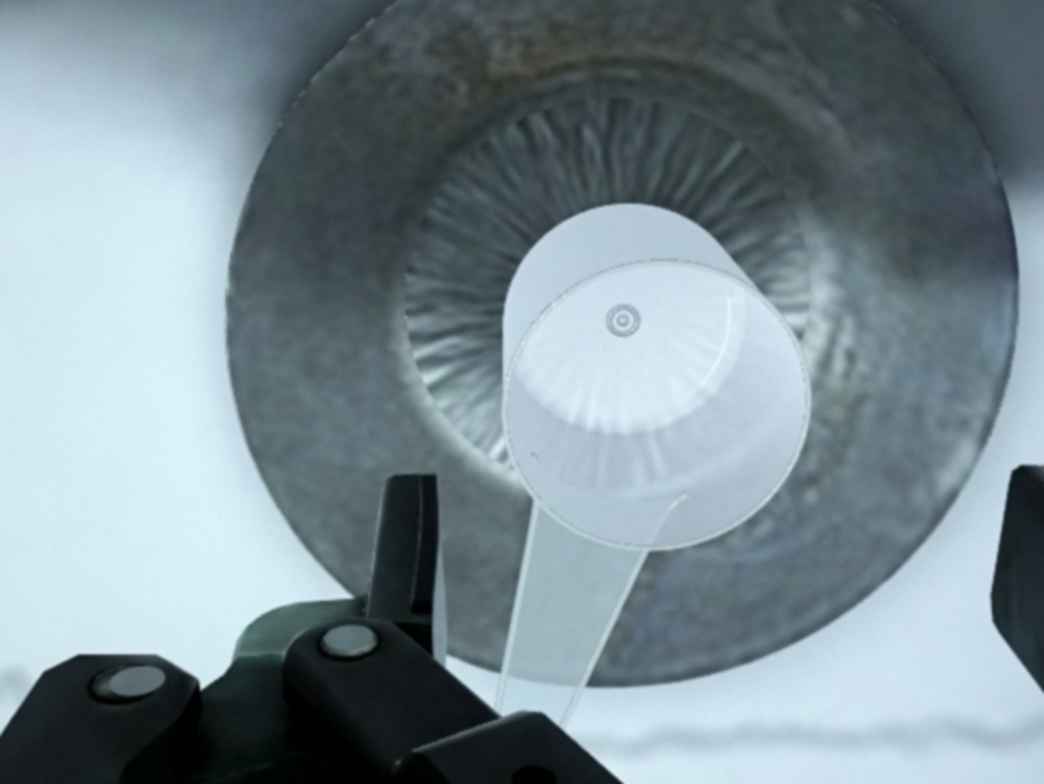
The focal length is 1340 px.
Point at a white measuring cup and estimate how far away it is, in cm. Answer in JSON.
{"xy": [656, 444], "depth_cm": 24.7}
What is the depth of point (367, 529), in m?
0.244
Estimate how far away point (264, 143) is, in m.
0.238
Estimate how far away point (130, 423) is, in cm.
25.6
